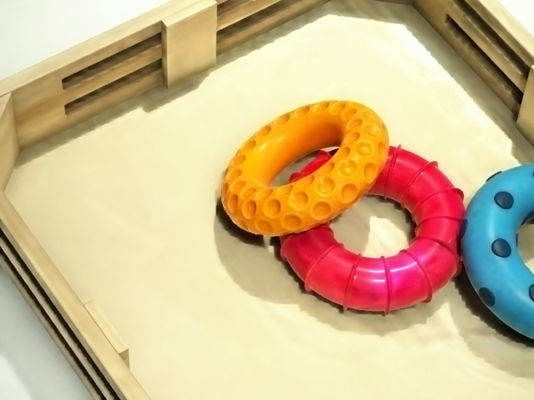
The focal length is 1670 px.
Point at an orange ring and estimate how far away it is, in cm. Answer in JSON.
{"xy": [259, 206], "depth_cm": 79.6}
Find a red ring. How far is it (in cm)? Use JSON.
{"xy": [435, 220], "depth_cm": 81.5}
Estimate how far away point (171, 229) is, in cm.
83.8
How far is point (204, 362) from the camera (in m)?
0.80
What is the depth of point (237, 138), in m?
0.87
